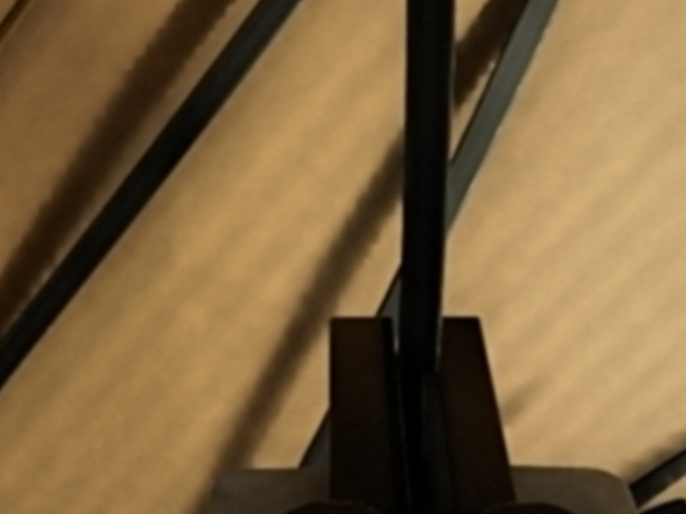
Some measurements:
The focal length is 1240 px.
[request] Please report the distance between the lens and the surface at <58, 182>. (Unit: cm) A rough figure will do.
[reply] Depth: 18 cm.
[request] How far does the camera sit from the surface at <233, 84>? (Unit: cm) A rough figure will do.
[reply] Its depth is about 16 cm.
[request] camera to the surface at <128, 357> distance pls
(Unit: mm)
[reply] The camera is 191 mm from the surface at <128, 357>.
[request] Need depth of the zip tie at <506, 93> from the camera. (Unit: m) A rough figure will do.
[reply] Maybe 0.17 m.
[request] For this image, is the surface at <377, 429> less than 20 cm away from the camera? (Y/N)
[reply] Y.
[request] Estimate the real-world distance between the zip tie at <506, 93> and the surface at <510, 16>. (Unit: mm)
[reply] Approximately 11 mm.
